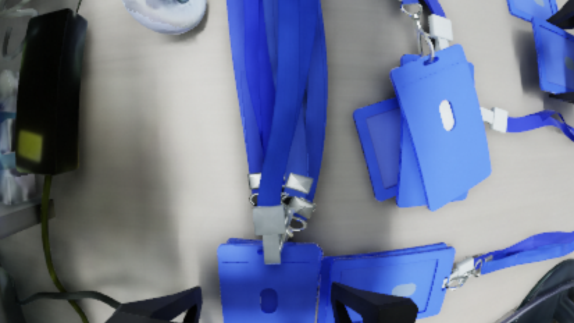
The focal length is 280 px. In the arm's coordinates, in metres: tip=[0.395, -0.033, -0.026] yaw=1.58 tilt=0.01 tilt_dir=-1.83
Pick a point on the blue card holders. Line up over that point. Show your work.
Blue card holders: pixel (405, 190)
Going straight down, the gripper lands at: (266, 287)
Offset right in the image ≈ 0.100 m
Offset up in the image ≈ 0.067 m
Image right, in the arm's axes = (cos(yaw), sin(yaw)) = (cos(1.58), sin(1.58)) = (-0.009, 1.000)
Image up, in the arm's axes = (-sin(yaw), cos(yaw)) = (-1.000, -0.009)
Move = offset right × image right + offset up × image up = 0.100 × (-0.009, 1.000) + 0.067 × (-1.000, -0.009) = (-0.068, 0.099) m
New position = tip + move = (0.395, -0.033) + (-0.068, 0.099) = (0.327, 0.066) m
Length of the move = √((-0.068)² + 0.099²) = 0.120 m
Lined up already (within 0.02 m)? 0.120 ≥ 0.02, so no
